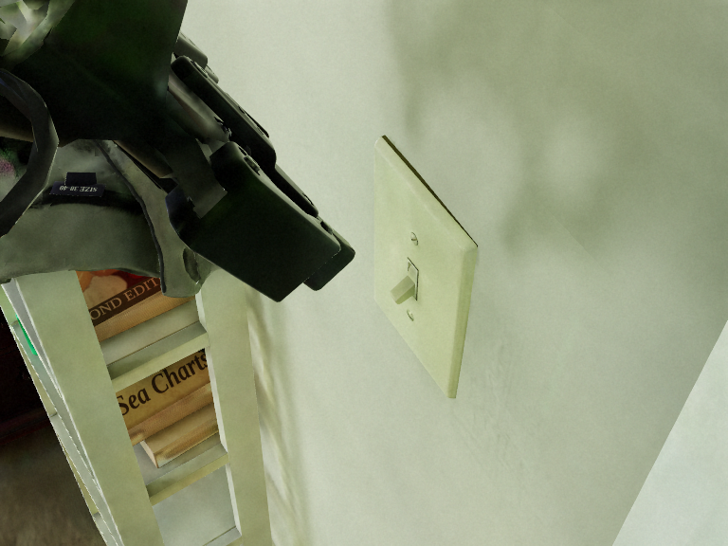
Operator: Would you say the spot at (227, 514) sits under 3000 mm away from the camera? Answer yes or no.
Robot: Yes
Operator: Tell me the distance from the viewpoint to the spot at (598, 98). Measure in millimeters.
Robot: Estimated at 264 mm.
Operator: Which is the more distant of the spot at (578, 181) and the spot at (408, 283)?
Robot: The spot at (408, 283) lies farther out.
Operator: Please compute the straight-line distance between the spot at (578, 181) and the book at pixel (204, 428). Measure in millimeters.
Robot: 812 mm or so.
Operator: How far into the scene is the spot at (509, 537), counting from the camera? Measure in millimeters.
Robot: About 476 mm from the camera.
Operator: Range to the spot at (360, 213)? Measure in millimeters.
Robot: I'd estimate 494 mm.
